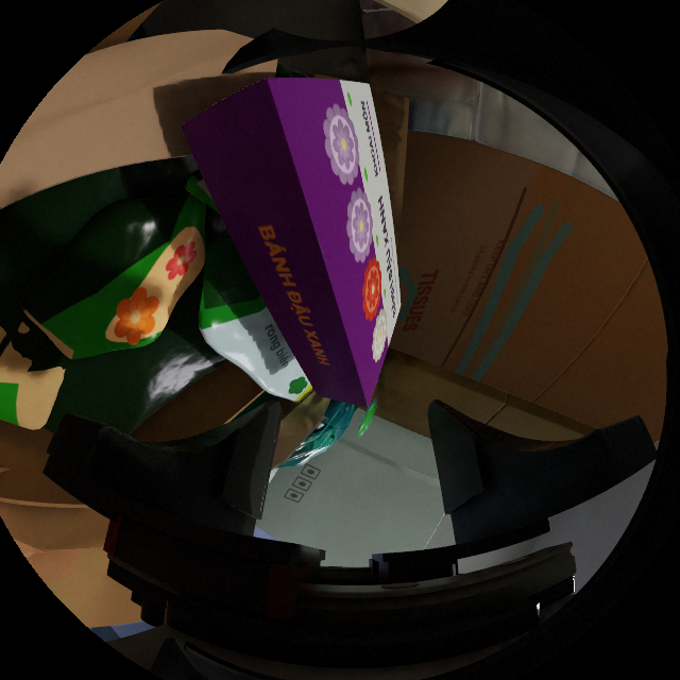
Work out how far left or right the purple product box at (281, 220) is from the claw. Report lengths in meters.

left by 0.034 m

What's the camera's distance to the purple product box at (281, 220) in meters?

about 0.105 m

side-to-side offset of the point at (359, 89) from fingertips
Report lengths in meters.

right by 0.002 m

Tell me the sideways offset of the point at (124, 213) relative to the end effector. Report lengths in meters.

left by 0.144 m

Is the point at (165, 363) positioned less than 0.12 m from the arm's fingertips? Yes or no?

no

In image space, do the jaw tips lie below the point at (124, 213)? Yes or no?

yes

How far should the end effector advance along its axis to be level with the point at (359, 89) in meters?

about 0.117 m

